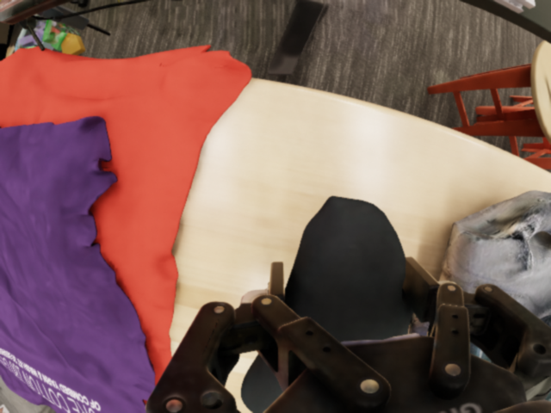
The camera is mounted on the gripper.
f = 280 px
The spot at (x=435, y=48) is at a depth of forty-one inches.
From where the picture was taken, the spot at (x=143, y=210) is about nine inches away.
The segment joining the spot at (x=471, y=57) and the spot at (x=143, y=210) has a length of sixty inches.
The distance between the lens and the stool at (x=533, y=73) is seventeen inches.
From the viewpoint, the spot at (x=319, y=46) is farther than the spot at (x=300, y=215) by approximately thirty-three inches.
